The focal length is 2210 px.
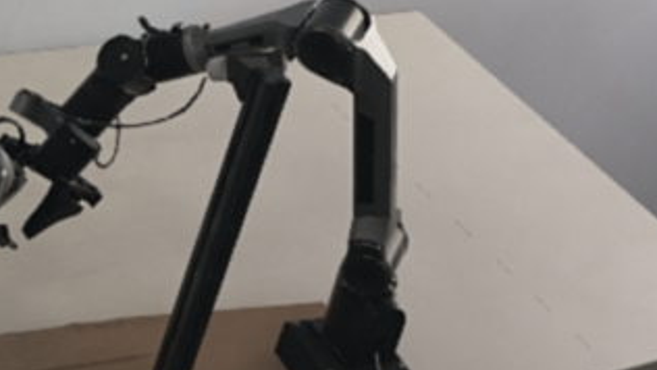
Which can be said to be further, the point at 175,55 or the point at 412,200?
the point at 412,200

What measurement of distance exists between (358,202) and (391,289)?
0.403ft

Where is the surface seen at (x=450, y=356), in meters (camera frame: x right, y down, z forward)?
(0.155, 0.219, 2.828)

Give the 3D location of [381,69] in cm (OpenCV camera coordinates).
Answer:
(5.9, -12.9, 247.8)

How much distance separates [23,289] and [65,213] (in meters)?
0.12

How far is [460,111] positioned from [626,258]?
0.38 m

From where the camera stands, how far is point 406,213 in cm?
308.6

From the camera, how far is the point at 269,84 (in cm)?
223.3

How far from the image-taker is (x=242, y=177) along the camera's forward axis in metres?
2.30

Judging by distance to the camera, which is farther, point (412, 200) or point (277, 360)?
point (412, 200)

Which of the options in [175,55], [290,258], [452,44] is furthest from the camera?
[452,44]

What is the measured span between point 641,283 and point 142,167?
2.378ft

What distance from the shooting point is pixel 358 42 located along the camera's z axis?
2.46 metres

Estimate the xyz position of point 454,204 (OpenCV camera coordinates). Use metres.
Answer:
(0.179, 0.028, 3.144)

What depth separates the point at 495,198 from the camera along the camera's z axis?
3194 mm

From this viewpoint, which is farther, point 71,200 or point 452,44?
point 452,44

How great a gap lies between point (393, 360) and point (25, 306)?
0.44 m

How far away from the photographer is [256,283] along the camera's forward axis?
2.83m

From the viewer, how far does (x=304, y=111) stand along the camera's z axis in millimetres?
3235

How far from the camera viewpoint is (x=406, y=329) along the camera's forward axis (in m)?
2.85

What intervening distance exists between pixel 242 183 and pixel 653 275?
1016 millimetres

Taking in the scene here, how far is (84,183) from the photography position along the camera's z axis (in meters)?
2.65

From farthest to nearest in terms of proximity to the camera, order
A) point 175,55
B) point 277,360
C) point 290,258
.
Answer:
point 290,258
point 277,360
point 175,55
